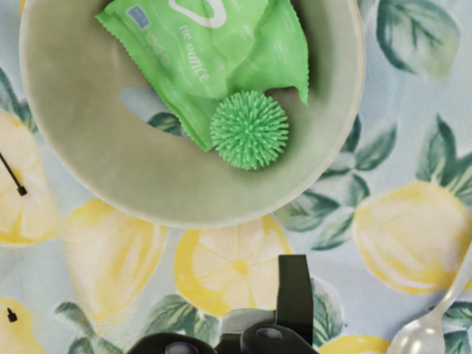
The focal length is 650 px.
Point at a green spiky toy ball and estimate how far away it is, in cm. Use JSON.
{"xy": [249, 123], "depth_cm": 30.7}
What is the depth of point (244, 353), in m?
0.121
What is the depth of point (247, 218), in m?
0.300
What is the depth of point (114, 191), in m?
0.302
